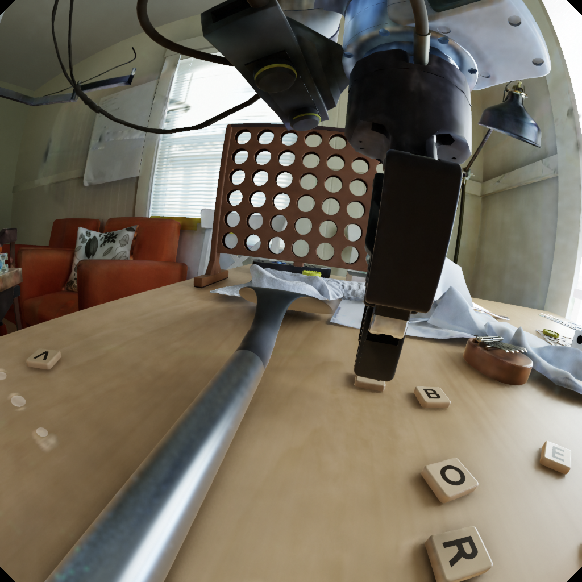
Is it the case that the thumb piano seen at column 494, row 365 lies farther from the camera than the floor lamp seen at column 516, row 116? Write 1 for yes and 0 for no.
0
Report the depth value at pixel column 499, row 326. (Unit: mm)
242
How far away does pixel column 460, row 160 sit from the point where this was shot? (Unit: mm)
122
